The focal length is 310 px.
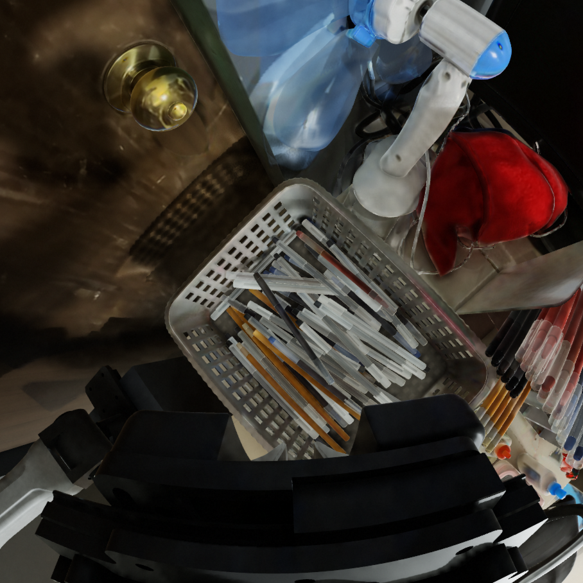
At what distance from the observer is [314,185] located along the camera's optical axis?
0.288 m

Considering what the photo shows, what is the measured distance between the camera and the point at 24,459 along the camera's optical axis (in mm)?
203

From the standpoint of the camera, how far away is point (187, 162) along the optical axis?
307 mm

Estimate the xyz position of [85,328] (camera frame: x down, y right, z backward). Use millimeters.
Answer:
(57, -316, -396)

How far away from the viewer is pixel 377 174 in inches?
10.83

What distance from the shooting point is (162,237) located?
386 mm

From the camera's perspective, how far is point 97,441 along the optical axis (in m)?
0.259

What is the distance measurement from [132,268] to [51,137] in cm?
24.2

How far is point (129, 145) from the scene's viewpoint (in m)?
0.232

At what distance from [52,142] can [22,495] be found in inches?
13.10

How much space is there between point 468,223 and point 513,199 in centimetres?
5.7

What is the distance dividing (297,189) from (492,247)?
0.238 m

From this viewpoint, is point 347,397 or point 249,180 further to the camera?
point 249,180

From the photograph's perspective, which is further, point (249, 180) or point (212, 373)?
point (249, 180)

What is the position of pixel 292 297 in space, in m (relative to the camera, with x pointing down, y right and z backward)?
(0.007, 0.001, -0.346)

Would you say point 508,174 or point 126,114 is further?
point 508,174

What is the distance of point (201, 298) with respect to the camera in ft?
1.093
